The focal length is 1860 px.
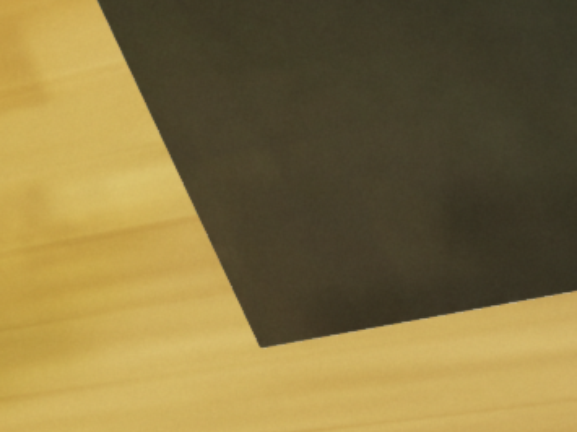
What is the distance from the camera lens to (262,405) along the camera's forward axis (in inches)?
50.38

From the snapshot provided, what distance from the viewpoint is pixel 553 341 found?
3.835ft

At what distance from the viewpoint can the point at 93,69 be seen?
47.07 inches

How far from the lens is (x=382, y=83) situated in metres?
0.61

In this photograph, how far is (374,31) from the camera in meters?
0.60

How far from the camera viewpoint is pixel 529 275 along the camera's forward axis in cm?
62.3

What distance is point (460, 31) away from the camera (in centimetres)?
58.8
